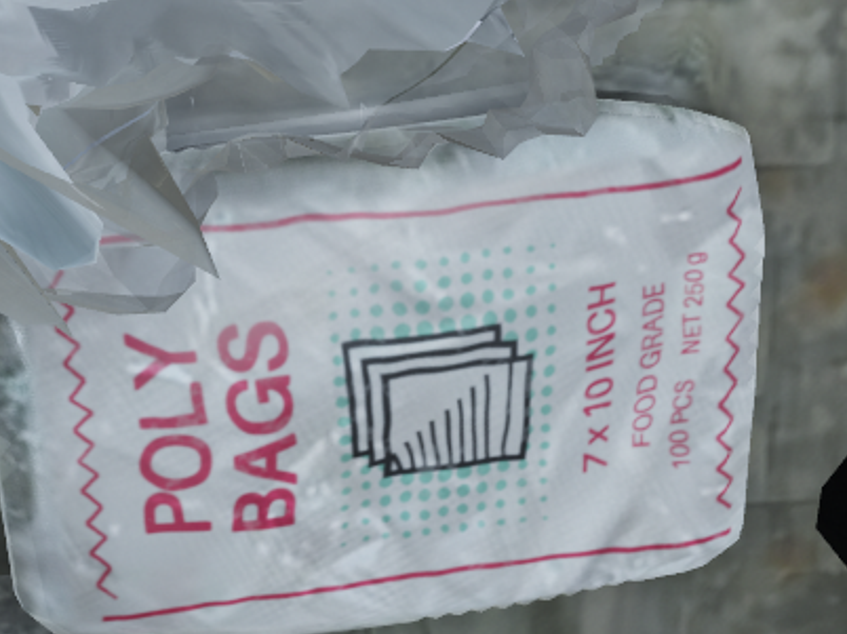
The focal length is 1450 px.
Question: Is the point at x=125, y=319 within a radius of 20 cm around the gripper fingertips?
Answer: No.

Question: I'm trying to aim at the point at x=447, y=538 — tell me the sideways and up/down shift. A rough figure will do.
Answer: 8 cm to the right / 20 cm down.

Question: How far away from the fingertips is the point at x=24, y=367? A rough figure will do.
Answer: 34 cm.

